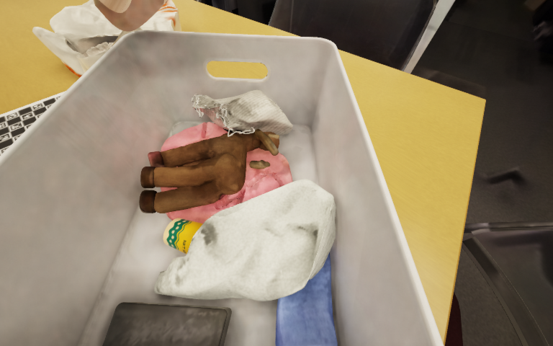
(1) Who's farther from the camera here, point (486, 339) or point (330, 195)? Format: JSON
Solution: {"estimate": "point (486, 339)"}
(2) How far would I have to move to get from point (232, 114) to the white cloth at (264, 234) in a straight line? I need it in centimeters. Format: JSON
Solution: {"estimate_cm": 17.3}
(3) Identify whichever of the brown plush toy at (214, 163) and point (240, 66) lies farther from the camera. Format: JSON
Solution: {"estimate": "point (240, 66)"}
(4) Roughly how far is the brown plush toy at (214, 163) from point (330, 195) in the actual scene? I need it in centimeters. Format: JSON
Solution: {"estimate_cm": 15.1}
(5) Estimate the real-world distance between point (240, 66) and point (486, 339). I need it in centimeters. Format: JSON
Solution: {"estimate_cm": 172.3}
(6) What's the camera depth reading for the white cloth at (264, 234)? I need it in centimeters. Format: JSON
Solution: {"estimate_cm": 23.5}
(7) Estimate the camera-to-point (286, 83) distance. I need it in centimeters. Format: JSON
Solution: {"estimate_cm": 33.2}
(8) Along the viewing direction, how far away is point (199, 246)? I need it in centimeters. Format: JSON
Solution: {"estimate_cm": 20.7}
